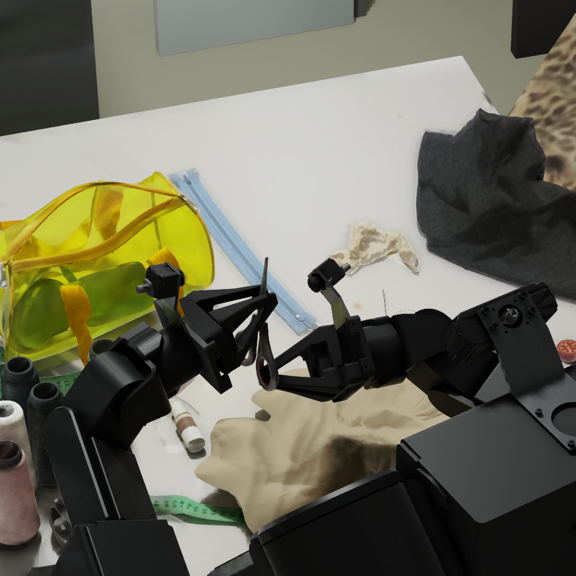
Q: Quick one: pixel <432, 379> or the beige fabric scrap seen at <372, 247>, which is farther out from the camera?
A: The beige fabric scrap seen at <372, 247> is further.
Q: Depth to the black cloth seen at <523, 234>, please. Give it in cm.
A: 278cm, roughly.
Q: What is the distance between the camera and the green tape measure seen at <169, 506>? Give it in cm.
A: It's 244cm away.
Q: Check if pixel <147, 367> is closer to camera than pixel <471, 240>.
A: Yes
